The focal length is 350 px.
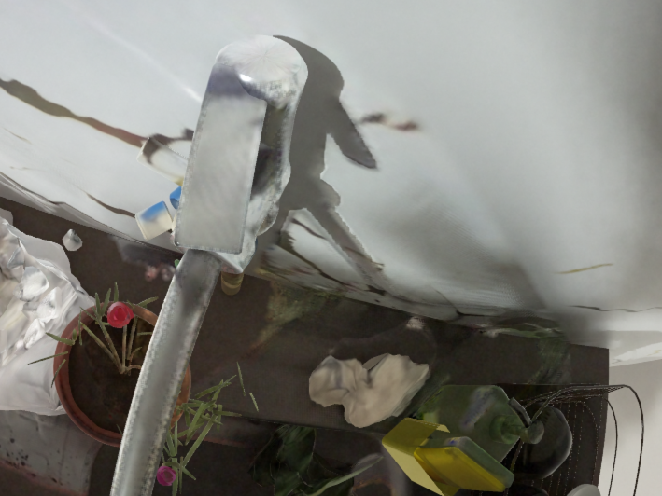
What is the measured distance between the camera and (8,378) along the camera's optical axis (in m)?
0.200

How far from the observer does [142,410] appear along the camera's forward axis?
100 mm

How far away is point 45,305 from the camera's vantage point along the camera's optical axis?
0.233 meters

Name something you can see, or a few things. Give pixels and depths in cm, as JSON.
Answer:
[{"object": "dark green leaves", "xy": [315, 476], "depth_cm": 30.8}, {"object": "wire dish rack", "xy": [558, 397], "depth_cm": 37.9}, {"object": "beige rag", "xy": [376, 380], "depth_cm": 32.2}, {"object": "round terracotta flower pot", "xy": [102, 391], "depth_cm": 21.5}, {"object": "chrome tap", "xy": [275, 76], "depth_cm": 8.3}]

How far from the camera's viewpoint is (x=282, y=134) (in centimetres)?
10.5

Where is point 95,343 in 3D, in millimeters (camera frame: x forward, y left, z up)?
(224, 185, -76)

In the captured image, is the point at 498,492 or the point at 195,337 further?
the point at 498,492

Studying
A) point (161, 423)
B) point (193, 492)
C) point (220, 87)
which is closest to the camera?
point (220, 87)

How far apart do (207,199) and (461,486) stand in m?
0.356

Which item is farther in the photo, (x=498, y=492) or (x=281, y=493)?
(x=498, y=492)

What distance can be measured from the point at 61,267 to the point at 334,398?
0.979 feet

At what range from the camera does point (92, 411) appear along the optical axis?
205 mm

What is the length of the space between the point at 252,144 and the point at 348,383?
30.1 cm

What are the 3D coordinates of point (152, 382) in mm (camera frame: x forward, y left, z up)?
(104, 62, -47)

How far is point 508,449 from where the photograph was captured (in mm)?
282

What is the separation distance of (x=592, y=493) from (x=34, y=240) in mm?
836

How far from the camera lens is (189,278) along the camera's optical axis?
11.6 cm

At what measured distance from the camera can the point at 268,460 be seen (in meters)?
0.333
